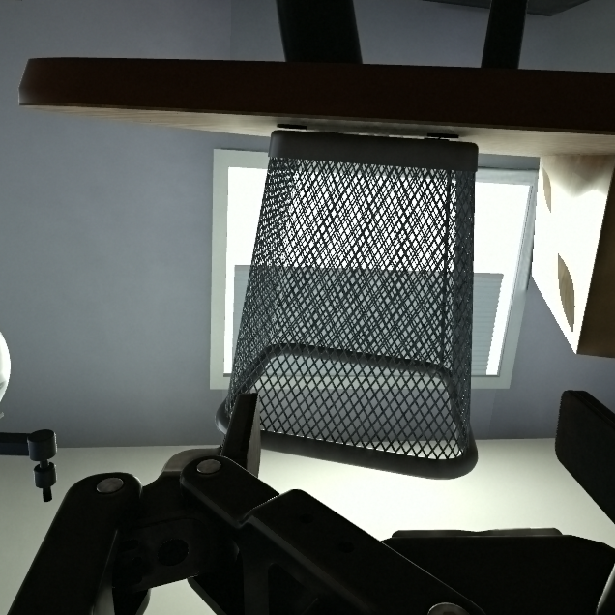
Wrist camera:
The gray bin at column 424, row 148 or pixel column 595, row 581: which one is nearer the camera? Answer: pixel column 595, row 581
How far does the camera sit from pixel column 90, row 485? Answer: roughly 103 mm
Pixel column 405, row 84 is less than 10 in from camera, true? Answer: yes
